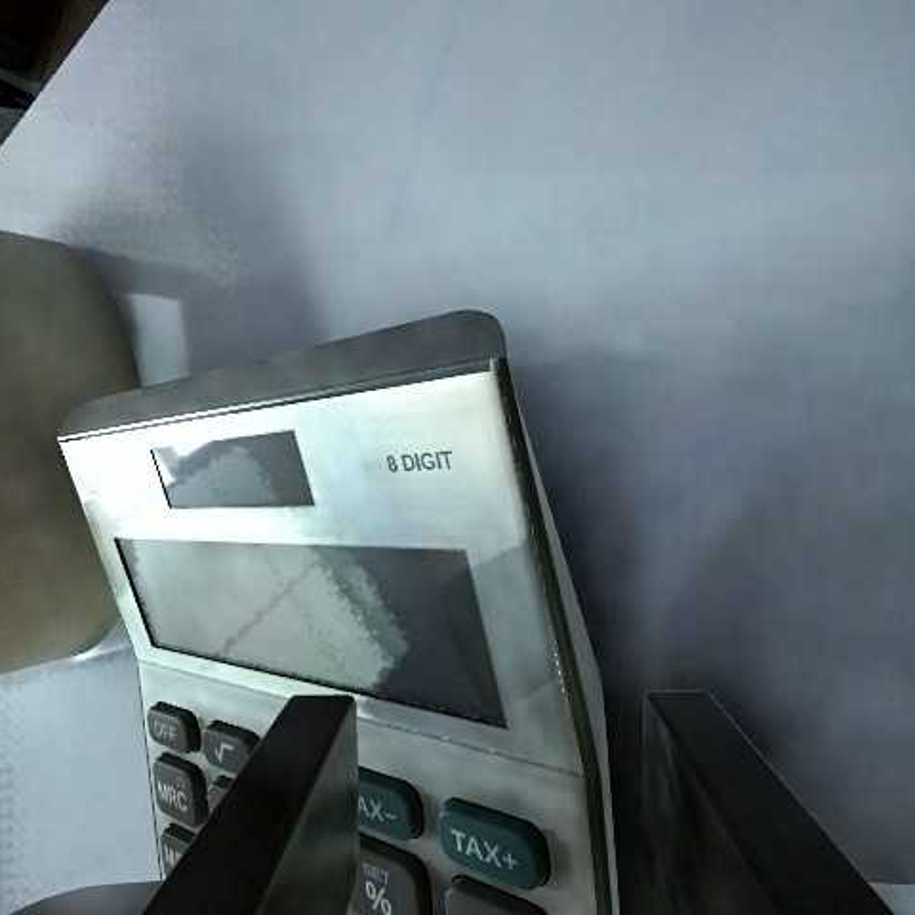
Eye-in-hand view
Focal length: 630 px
Input: The distance from the gripper fingertips to the spot at pixel [509, 347] is what in metres?
Output: 0.055 metres
Input: How far apart sideways are the gripper tips and the spot at pixel [203, 203], and in what direction in metres?
Output: left by 0.060 metres
Input: how much do i slide the jaws over and up or down so they're lined up on the spot at pixel [462, 748]
Report lengths in metres.
Output: left by 0.005 metres and up by 0.001 metres
Input: how far do the fingers have to go forward to get to the spot at pixel [462, 748]
Report lengths in metres.
Output: 0.005 metres
Input: What distance along the pointing axis separates the jaws from the spot at pixel [203, 203] in metres?
Output: 0.063 metres
Input: In the image, to point at the spot at pixel [203, 203], up or down for the end effector?
Output: up
